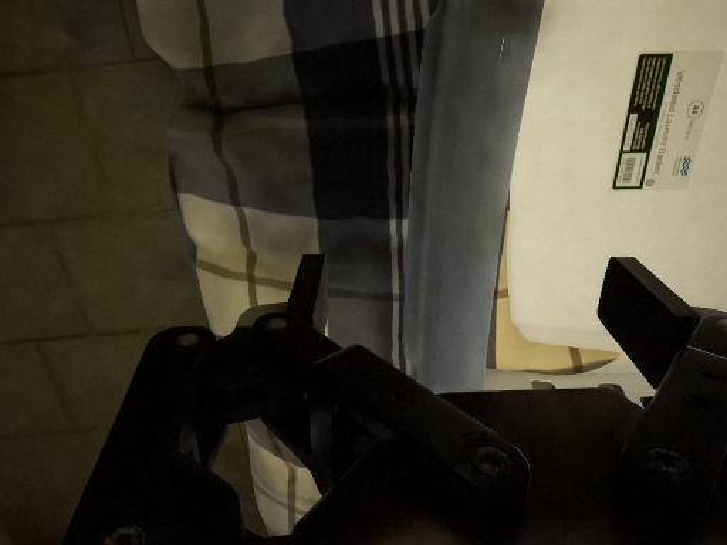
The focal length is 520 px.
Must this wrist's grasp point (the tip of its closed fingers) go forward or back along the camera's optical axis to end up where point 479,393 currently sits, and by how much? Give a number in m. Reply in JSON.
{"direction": "back", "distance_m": 0.074}

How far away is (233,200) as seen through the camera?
1.478 feet

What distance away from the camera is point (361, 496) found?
7.6 centimetres

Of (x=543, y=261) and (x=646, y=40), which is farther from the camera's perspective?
(x=543, y=261)

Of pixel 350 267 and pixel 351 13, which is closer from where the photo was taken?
pixel 351 13

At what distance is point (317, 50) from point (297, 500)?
1.618 feet

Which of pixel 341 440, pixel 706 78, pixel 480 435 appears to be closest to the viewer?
pixel 480 435

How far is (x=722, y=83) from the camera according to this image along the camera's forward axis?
15.11 inches

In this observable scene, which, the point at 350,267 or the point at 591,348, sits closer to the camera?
the point at 350,267

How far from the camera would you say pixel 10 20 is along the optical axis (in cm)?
98.7

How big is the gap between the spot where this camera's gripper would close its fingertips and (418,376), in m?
0.059

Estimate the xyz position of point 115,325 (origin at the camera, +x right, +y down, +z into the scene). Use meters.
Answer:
(-0.619, 0.133, 1.291)

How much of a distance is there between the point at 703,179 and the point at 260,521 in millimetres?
1579

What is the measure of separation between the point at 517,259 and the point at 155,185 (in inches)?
36.23

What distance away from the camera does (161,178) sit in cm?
112.3

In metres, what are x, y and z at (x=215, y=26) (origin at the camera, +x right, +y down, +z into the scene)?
(-0.110, -0.183, 0.384)

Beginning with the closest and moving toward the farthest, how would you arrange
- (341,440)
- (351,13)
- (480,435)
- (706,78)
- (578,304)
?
(480,435) → (341,440) → (351,13) → (706,78) → (578,304)

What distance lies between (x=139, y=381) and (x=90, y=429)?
62.35 inches

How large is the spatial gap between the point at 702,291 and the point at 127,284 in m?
1.166

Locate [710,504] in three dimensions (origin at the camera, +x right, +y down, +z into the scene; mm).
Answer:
(51, 34, 76)

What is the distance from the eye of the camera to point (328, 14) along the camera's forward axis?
0.347m

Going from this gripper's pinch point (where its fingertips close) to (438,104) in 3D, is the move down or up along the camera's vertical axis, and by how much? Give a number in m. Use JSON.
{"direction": "up", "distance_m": 0.049}

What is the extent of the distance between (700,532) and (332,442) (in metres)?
0.059

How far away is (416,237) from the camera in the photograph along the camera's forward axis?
181 millimetres

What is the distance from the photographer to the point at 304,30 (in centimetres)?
35.4

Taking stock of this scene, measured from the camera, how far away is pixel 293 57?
36.2cm

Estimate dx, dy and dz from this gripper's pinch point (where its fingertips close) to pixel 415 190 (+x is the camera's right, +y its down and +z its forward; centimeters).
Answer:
(-1.4, -2.5, 0.2)
